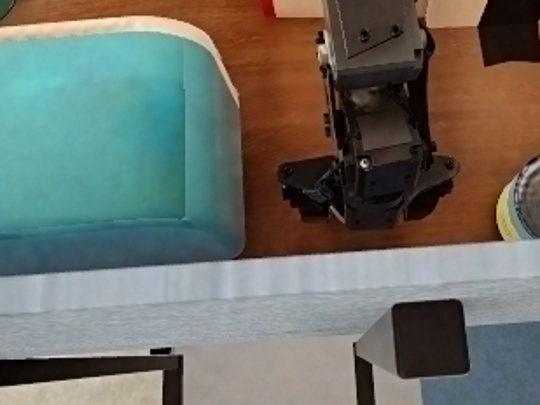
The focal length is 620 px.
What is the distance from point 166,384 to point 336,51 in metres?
0.91

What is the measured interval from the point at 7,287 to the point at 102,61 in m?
0.18

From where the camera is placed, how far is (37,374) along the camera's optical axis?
59.2 centimetres

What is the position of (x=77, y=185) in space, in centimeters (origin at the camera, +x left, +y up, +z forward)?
(8.4, 0.8, 28.9)

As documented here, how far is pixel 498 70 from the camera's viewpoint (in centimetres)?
43.4

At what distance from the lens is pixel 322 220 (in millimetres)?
373

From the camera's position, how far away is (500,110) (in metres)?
0.43

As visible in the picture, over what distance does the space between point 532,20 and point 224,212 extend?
278mm

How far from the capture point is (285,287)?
0.455ft

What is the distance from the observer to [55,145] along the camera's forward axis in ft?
0.97

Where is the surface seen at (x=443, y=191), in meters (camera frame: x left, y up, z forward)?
(-0.100, 0.007, 0.353)

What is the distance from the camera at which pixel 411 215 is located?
1.231ft

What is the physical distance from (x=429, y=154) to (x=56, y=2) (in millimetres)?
347

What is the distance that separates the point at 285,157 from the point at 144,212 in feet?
0.56

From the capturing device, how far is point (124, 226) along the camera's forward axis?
28.8 centimetres

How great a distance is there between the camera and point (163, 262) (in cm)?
39.3

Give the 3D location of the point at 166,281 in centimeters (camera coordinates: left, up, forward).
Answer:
(2.2, -1.7, 14.3)
